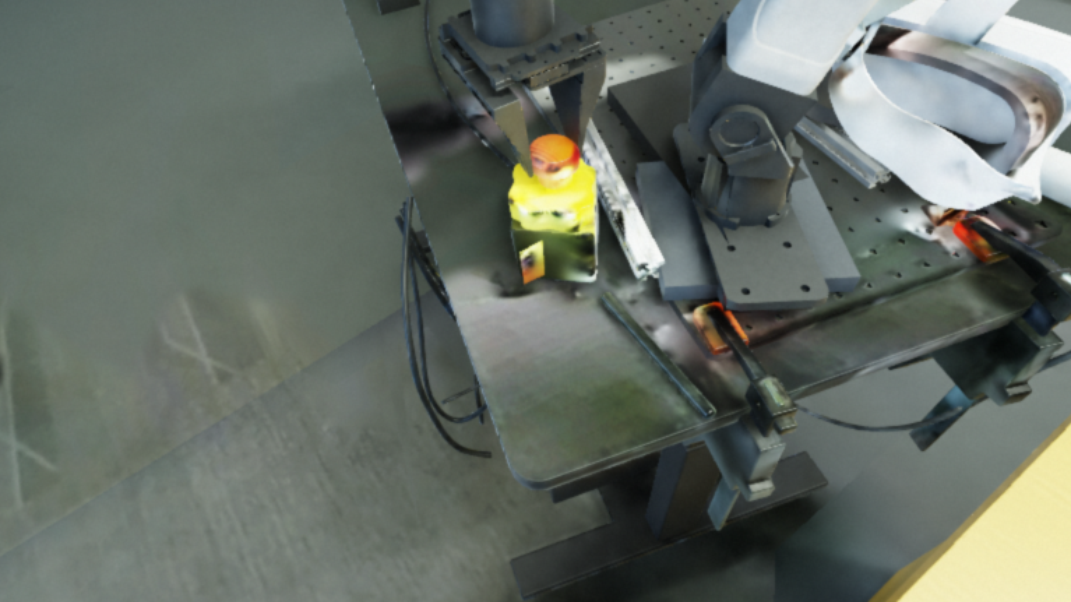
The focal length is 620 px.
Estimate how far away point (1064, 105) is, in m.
0.438
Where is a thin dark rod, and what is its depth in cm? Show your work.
Location: (650, 345)
Endpoints: (603, 294), (713, 417)
Apparent size = sqrt((713 - 603)^2 + (417 - 294)^2) = 165 px
Real size: about 12.2 cm
Depth = focal length * real size / apparent size = 620 * 12.2 / 165 = 45.8 cm
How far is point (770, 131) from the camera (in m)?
0.401
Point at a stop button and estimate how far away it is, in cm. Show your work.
Location: (556, 214)
Endpoints: (509, 209), (597, 207)
Apparent size = sqrt((597 - 509)^2 + (209 - 207)^2) = 88 px
Real size: about 6.8 cm
Depth = focal length * real size / apparent size = 620 * 6.8 / 88 = 47.9 cm
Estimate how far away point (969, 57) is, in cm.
45.4
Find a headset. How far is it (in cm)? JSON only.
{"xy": [957, 134], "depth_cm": 51.4}
